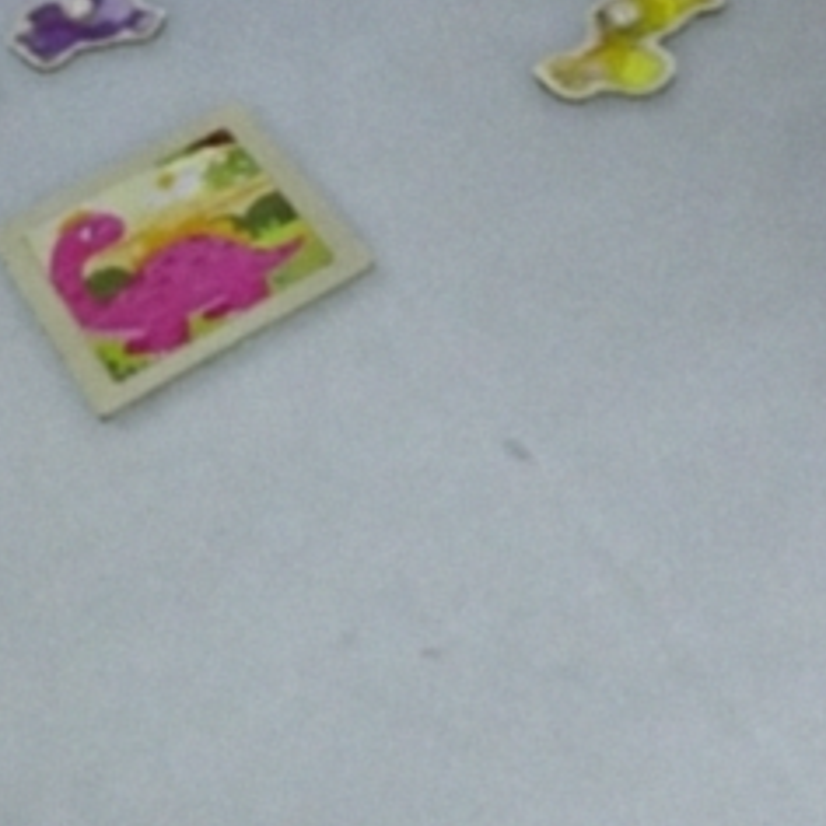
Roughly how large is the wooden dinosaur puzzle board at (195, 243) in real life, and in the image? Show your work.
Actual span: about 11.1 cm
Edges: (45, 329), (307, 180)
Span in pixels = sqrt((307 - 45)^2 + (329 - 180)^2) = 301 px
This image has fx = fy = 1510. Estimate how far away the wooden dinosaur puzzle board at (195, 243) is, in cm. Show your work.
Distance = focal length * actual span / span in pixels = 1510 * 11.1 / 301 = 55.7 cm
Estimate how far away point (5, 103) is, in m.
0.627
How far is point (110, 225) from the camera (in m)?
0.566
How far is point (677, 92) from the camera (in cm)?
56.5
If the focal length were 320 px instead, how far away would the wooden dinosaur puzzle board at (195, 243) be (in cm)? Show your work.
Distance = focal length * actual span / span in pixels = 320 * 11.1 / 301 = 11.8 cm
